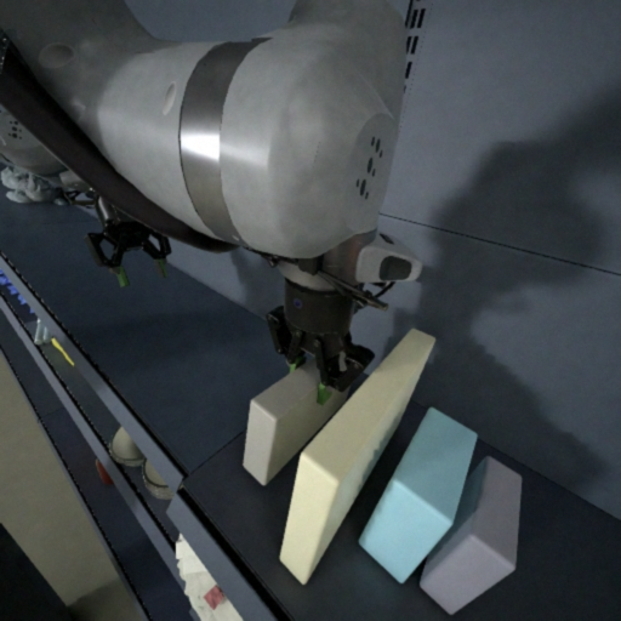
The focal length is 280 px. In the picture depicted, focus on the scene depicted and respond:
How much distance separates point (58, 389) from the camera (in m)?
0.903

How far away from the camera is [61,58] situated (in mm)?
123

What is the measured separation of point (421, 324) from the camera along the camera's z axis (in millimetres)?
470

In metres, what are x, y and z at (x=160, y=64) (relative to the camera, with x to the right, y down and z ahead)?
(-0.065, -0.106, 0.121)

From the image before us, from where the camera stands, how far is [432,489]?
249mm

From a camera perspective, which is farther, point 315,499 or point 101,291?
point 101,291

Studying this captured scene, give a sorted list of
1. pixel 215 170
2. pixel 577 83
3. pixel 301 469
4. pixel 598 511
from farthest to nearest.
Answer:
pixel 598 511, pixel 577 83, pixel 301 469, pixel 215 170

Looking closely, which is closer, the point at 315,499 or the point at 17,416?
the point at 315,499

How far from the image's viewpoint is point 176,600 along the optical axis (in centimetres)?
85.7

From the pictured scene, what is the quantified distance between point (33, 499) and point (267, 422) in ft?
5.124

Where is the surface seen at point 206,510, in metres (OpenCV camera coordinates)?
(-0.121, 0.232, 0.325)

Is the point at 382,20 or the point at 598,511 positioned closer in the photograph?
the point at 382,20

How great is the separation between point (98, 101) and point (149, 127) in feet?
0.109

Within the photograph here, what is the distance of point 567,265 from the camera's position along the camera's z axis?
336 mm

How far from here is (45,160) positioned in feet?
1.568

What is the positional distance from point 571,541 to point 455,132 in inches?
21.23

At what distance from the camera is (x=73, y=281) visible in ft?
2.355

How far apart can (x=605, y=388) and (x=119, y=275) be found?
0.783 m

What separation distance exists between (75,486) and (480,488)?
1442 millimetres

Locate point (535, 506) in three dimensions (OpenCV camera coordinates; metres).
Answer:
(0.309, 0.269, 0.384)

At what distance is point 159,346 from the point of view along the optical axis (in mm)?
556

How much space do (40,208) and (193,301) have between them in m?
1.067

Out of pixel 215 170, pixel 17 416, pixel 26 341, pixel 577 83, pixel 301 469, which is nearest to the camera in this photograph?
pixel 215 170
